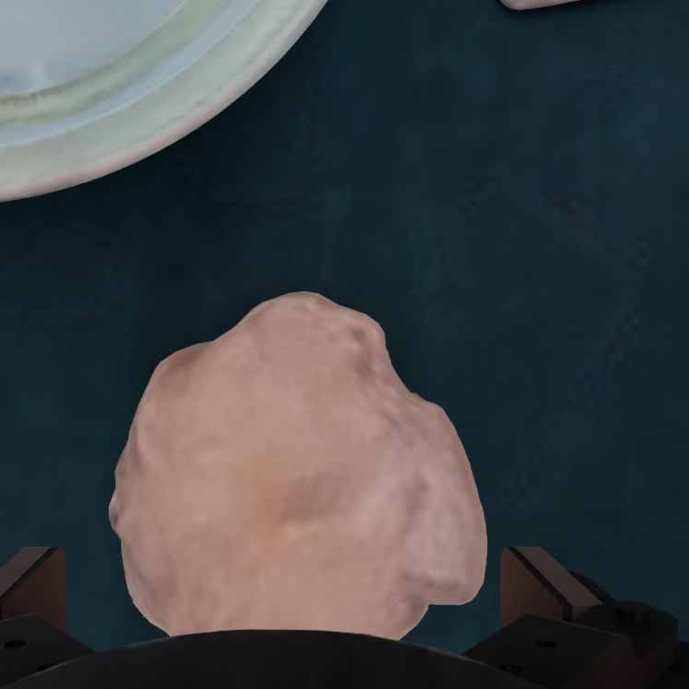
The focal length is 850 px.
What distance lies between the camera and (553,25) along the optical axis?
315 mm

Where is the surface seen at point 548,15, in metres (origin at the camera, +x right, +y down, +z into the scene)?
(0.075, -0.121, 0.315)

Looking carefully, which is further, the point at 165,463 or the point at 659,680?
the point at 165,463

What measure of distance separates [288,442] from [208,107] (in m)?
0.093

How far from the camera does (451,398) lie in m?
0.317

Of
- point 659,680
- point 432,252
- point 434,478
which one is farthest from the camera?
point 432,252

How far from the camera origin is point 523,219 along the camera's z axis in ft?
1.040

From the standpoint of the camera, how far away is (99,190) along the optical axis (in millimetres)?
305

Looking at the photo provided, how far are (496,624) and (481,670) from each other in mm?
291

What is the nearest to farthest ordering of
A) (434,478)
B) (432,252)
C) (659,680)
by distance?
(659,680) → (434,478) → (432,252)

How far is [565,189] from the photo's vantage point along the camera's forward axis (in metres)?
0.318

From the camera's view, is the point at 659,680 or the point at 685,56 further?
the point at 685,56

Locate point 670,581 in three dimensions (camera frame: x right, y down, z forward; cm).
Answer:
(12.0, 8.8, 32.6)

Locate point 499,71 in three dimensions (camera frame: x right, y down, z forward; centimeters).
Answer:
(5.7, -10.0, 31.5)

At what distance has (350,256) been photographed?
0.313m

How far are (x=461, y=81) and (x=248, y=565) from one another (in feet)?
0.623

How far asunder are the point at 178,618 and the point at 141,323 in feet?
0.362

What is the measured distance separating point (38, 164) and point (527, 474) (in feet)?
0.667

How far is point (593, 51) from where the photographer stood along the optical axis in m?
0.317

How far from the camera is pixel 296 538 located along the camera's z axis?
22.8 cm

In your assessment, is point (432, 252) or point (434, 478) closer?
point (434, 478)

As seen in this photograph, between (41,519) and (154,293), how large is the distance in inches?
3.66

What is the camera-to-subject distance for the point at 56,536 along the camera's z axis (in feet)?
1.010
